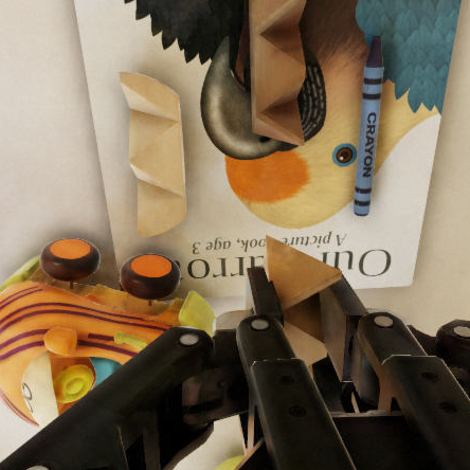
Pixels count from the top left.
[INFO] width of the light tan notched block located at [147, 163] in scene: 0.023 meters
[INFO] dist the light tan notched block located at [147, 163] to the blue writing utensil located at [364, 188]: 0.106 meters
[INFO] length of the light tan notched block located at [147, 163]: 0.069 meters
